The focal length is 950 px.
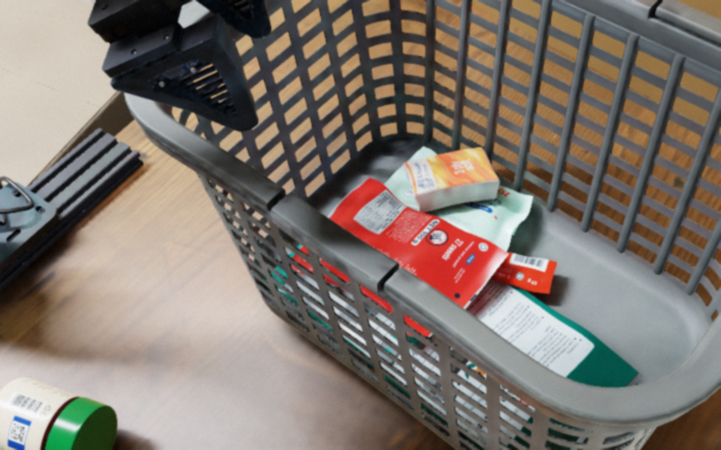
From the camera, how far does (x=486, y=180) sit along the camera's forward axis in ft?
2.688

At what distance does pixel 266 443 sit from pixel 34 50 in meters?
1.034

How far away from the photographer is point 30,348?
0.847 m

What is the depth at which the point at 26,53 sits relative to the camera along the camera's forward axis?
156.7 cm

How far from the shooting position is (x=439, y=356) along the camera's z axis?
59.4cm

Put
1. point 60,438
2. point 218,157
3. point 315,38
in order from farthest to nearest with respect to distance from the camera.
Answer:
1. point 315,38
2. point 60,438
3. point 218,157

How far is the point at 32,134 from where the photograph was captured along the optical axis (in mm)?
1454

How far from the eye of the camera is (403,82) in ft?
2.835

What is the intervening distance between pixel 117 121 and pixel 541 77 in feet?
3.071

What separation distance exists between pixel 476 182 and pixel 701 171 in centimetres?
19.2

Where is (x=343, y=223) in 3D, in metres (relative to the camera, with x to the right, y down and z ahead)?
(-0.015, -0.001, 0.831)

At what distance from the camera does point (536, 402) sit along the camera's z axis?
0.488 m

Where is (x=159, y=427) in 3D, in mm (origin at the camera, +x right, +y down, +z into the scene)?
(-168, 170, 791)

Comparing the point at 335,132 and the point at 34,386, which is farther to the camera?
the point at 335,132

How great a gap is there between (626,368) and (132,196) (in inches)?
19.71

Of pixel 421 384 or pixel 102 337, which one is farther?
pixel 102 337

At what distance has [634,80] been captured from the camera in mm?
978
